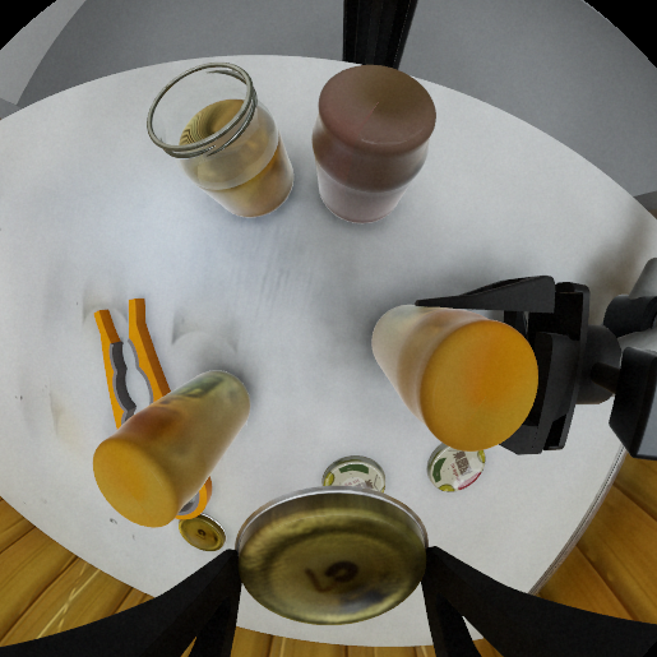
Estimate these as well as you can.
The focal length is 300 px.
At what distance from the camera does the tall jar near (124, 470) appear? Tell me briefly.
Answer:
Depth: 106 millimetres.
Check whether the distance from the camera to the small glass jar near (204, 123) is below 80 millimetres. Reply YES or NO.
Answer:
NO
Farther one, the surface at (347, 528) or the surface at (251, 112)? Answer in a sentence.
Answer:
I think the surface at (251, 112).
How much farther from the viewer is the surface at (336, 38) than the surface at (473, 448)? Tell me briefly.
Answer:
Something like 761 millimetres.
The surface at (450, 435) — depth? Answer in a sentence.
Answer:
I'd estimate 101 millimetres.
